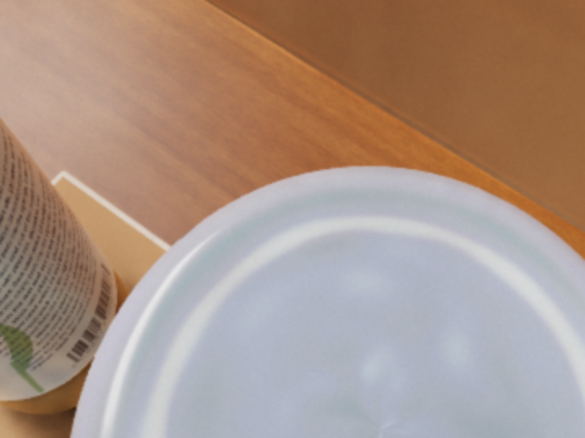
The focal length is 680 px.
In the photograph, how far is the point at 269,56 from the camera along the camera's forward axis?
0.387 metres

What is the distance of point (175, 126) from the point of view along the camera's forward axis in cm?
37.0

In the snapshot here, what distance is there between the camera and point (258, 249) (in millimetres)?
39

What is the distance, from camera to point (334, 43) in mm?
350

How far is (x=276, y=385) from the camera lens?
35mm

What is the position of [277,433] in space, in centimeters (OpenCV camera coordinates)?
(-0.1, 1.0, 3.4)

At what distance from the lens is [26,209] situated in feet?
0.464

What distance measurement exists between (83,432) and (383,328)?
0.016 metres

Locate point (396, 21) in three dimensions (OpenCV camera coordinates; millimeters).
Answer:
(48, -90, 302)

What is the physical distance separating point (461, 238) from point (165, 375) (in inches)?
0.69

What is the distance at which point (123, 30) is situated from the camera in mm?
400

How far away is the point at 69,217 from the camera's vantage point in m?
0.166

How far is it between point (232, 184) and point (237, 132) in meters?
0.032

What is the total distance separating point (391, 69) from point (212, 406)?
1.032 ft

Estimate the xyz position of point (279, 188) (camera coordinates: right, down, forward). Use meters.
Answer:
(-0.001, -0.002, 0.041)

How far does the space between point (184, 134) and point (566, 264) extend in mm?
341

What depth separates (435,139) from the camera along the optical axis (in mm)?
355
